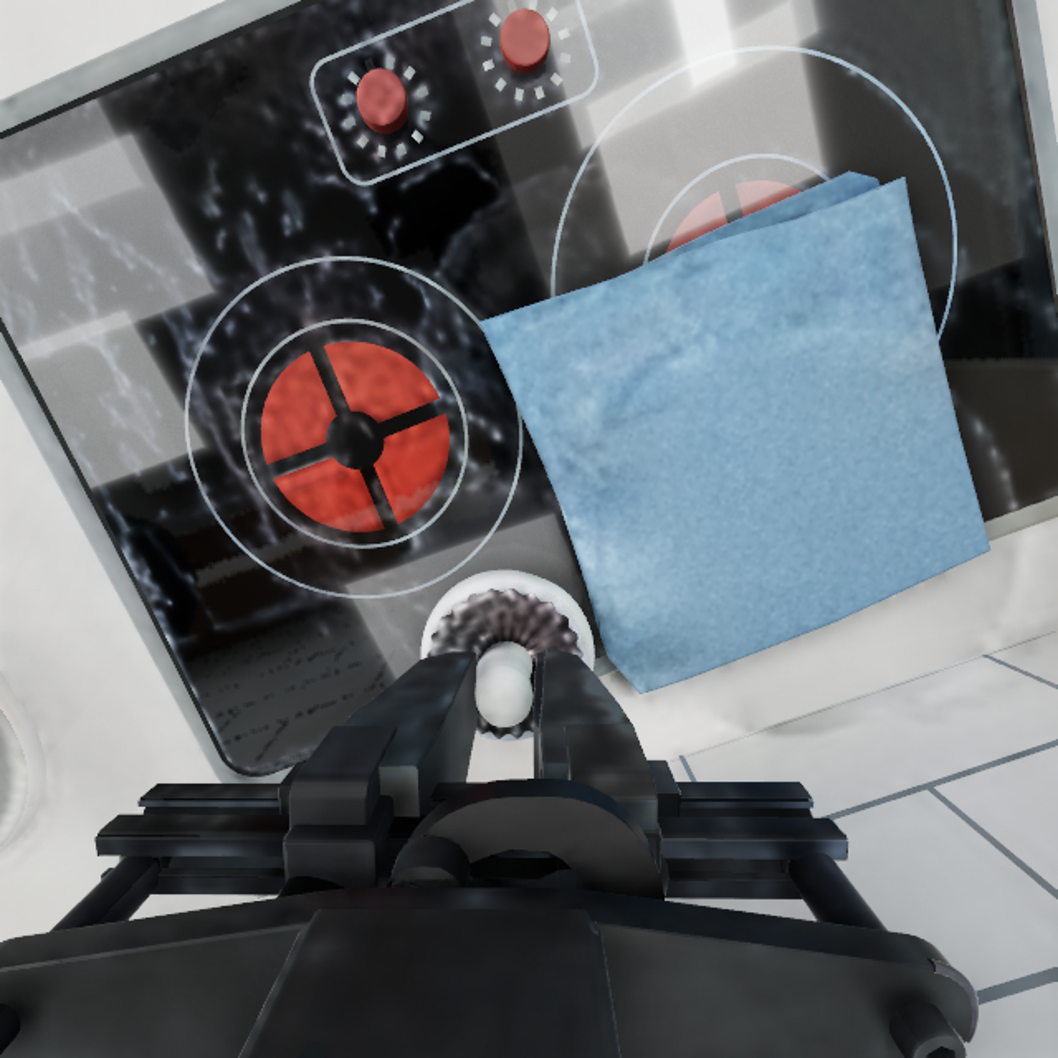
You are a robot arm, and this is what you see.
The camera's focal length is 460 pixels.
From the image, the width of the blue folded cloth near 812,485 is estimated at 4.1 in.
